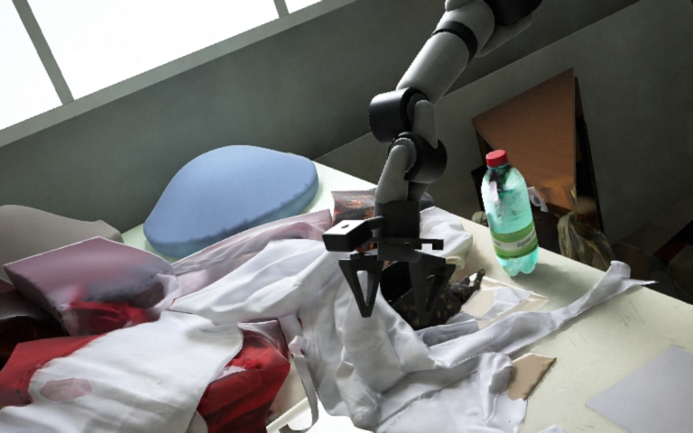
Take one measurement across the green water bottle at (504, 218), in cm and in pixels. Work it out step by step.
Actual size ≈ 6.6 cm
Edges: (488, 222), (531, 213)
Size in the image = √((531 − 488)² + (222 − 213)²) = 44 px
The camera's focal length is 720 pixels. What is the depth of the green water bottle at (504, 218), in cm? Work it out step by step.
Distance from the camera = focal length × actual size / size in the image = 720 × 6.6 / 44 = 108.0 cm
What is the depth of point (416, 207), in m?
0.873
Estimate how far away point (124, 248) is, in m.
1.397
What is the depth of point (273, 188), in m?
1.615
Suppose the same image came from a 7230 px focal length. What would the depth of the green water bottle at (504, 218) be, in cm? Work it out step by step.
Distance from the camera = focal length × actual size / size in the image = 7230 × 6.6 / 44 = 1084.5 cm
